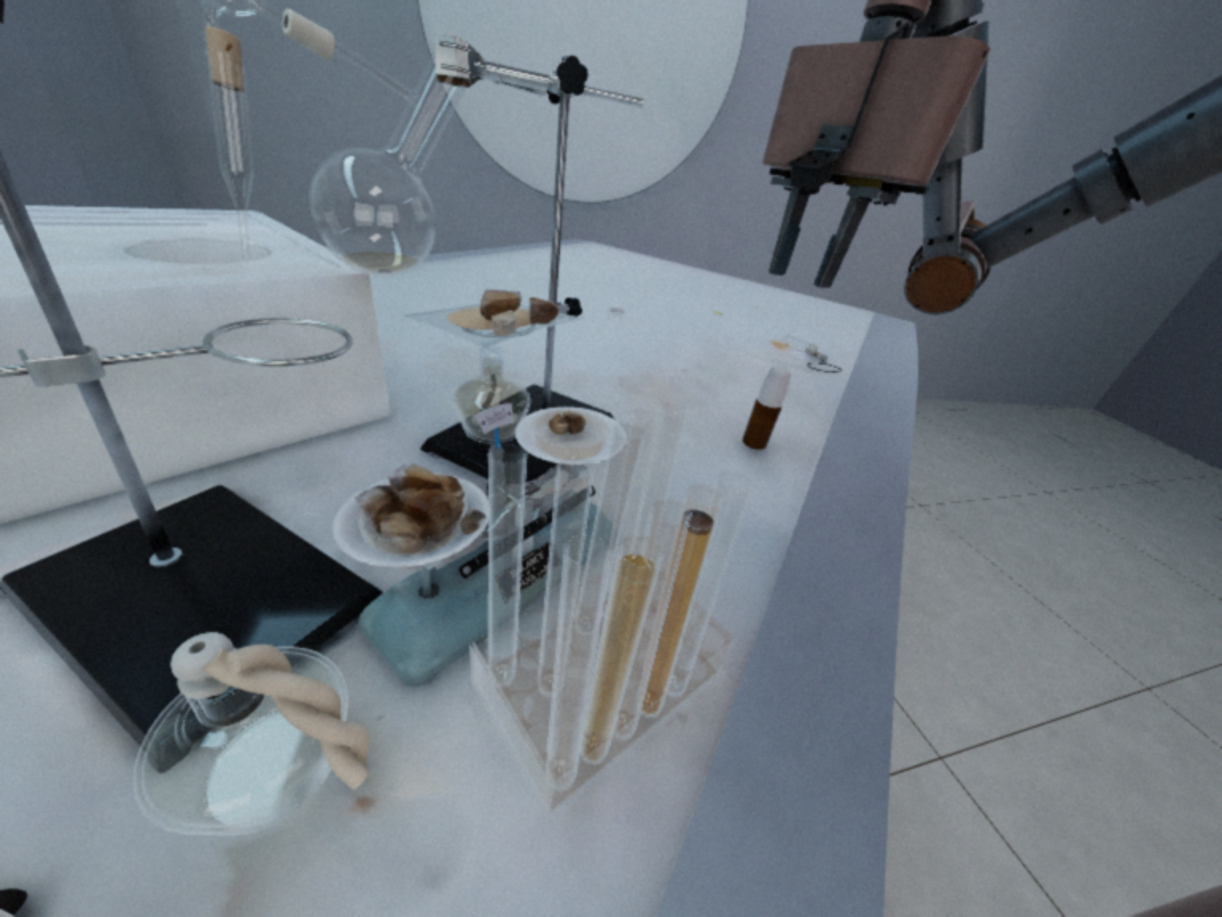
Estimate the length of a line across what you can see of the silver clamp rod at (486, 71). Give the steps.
True size ≈ 9.7 cm
Opposite edges: (436, 51), (545, 96)
Apparent size = √((545 - 436)² + (96 - 51)²) = 118 px
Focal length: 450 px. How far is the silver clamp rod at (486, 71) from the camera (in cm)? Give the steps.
Distance from the camera = focal length · true size / apparent size = 450 · 9.7 / 118 = 37.0 cm
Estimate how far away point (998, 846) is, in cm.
91.5
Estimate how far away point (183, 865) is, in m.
0.198
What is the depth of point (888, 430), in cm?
69.0
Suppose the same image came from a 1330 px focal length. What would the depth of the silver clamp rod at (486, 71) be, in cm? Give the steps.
Distance from the camera = focal length · true size / apparent size = 1330 · 9.7 / 118 = 109.3 cm
